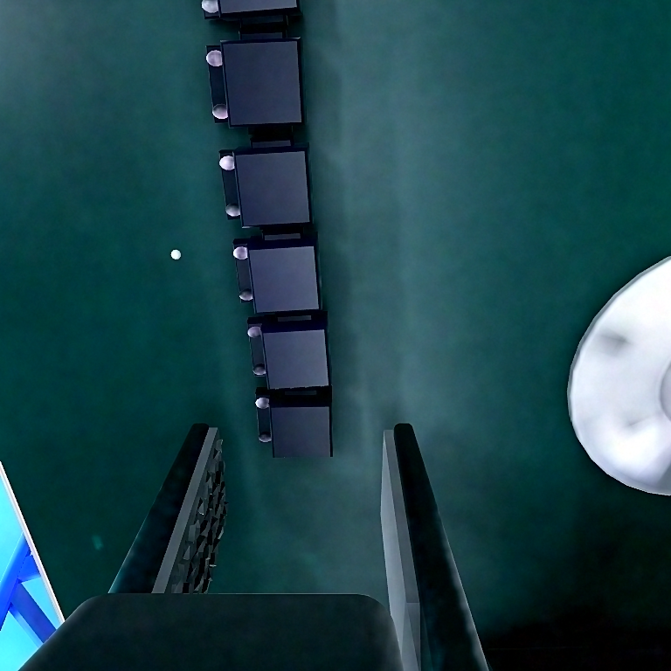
Let me know the depth of the spot at pixel (x=120, y=231). Report lengths in inches. Answer in JSON. -> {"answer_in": 5.4}
Let me know the depth of the spot at pixel (x=44, y=409). Report lengths in inches. Answer in JSON. -> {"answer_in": 6.1}
Let me know the depth of the spot at pixel (x=494, y=124). Report lengths in inches. Answer in JSON. -> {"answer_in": 5.0}
